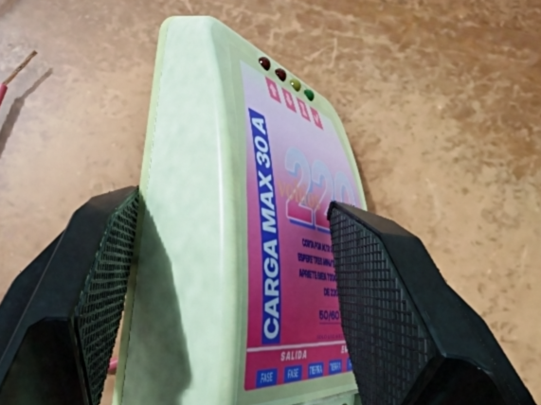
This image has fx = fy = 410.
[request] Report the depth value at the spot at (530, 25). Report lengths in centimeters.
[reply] 19.6
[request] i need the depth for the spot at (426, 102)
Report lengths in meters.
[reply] 0.179
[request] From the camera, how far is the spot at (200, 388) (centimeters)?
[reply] 7.5
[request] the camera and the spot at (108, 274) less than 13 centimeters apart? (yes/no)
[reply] yes
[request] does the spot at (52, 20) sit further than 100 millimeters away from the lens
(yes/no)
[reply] yes
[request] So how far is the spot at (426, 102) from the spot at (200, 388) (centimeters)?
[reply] 14.7
